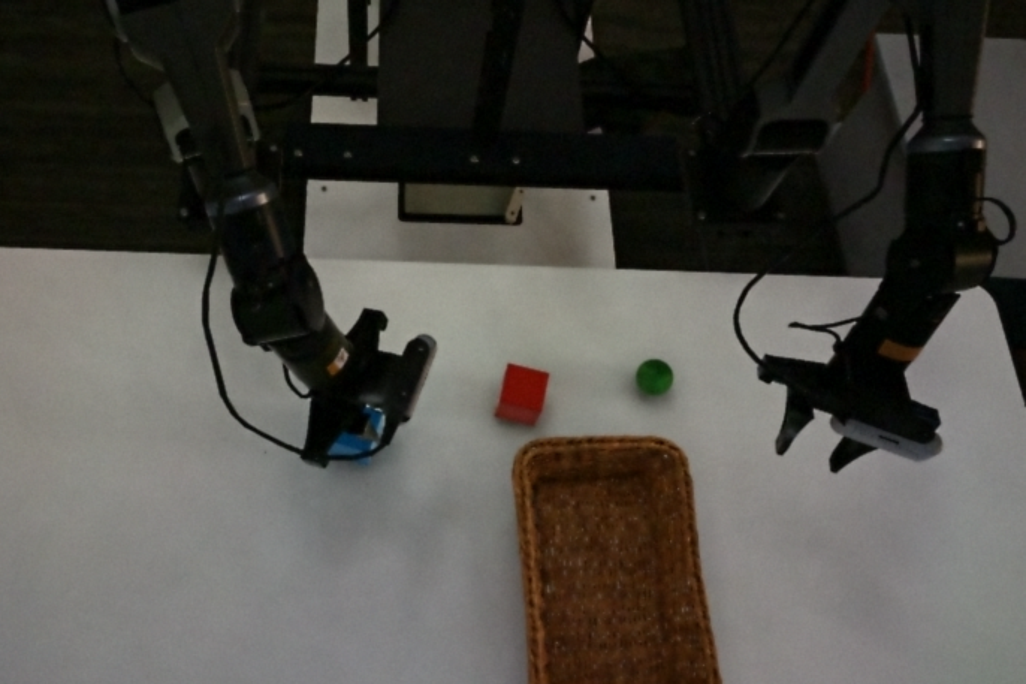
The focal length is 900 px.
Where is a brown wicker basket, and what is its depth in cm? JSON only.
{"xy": [664, 565], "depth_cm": 96.2}
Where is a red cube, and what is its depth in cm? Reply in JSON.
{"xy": [527, 410], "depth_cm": 100.4}
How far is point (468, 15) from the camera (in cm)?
123.9
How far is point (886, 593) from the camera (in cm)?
99.8
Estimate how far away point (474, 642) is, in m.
0.938
